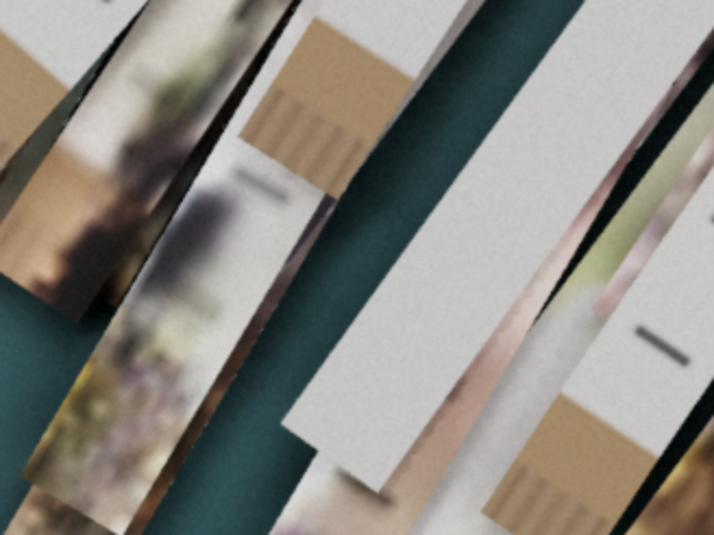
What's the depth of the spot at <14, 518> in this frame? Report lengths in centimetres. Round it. 72 cm.
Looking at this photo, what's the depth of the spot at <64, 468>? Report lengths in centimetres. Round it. 71 cm.
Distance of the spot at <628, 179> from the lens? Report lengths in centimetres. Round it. 72 cm.
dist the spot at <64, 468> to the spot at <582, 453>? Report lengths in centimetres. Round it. 4 cm.
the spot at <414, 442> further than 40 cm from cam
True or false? True.
